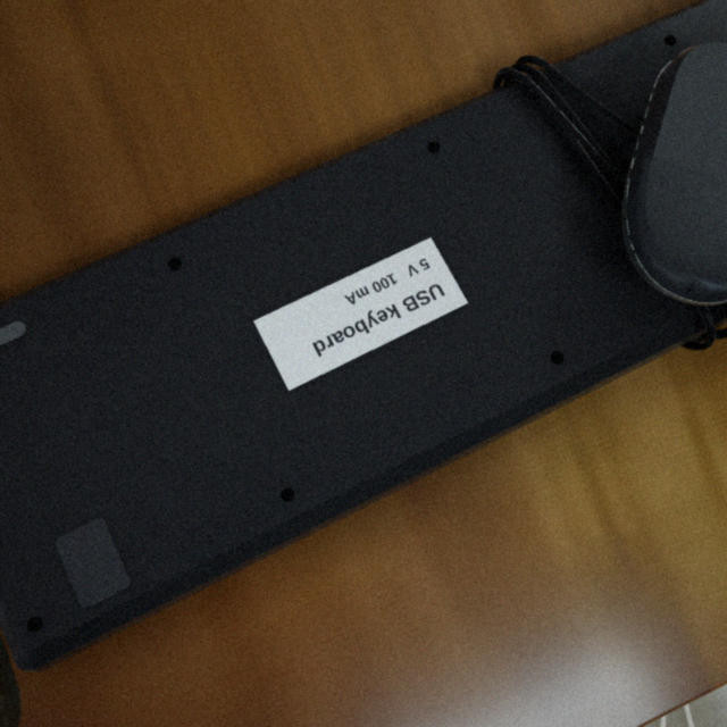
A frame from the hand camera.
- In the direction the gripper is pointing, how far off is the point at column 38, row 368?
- 19.2 cm
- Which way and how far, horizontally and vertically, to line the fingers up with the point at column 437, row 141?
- 2.7 cm right / 1.5 cm up
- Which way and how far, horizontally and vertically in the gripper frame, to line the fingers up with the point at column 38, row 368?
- 12.2 cm left / 5.5 cm down
